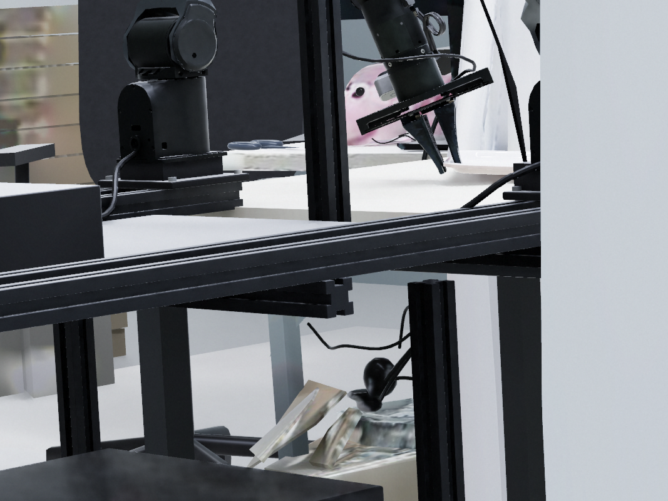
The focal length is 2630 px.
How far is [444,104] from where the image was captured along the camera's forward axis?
3.02 meters

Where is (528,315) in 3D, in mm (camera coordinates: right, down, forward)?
(253, 85, 3435)

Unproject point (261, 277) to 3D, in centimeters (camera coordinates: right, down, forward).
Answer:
(-5.7, 2.1, 205.2)

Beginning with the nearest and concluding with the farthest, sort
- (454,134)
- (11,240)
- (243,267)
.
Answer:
1. (243,267)
2. (11,240)
3. (454,134)

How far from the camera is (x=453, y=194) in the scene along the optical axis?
112.37 inches

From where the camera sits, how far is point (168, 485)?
243.2 centimetres

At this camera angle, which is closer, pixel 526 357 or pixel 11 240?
pixel 11 240

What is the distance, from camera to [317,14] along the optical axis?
2.55 metres

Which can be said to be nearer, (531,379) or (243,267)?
(243,267)

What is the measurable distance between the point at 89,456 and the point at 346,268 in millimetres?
585

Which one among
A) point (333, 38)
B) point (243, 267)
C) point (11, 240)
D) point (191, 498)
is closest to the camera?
point (243, 267)

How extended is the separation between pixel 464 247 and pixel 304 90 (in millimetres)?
414

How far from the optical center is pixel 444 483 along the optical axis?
7.624 ft

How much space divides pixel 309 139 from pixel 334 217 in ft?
0.26

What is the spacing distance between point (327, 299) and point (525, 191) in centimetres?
35.4

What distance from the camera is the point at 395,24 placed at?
299.5cm

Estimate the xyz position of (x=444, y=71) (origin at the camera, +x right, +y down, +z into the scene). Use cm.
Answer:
(18.7, -30.3, 446.7)

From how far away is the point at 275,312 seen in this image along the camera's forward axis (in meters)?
2.14

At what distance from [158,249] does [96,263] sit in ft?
1.12

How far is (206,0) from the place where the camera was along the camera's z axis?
111.08 inches

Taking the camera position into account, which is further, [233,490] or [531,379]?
[531,379]

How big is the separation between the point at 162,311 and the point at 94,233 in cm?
74.7

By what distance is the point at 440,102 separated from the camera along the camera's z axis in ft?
9.86
